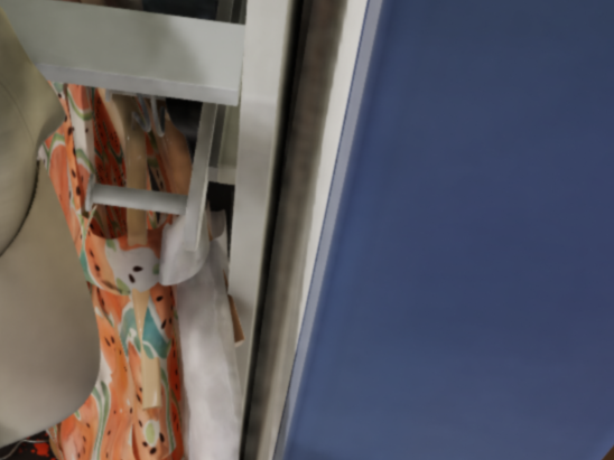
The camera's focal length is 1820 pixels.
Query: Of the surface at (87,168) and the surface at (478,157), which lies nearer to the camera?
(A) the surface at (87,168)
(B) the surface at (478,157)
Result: B
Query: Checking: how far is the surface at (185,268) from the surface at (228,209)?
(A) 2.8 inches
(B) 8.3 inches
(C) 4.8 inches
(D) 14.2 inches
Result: A
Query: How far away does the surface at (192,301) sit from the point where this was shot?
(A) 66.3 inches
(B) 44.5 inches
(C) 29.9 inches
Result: B
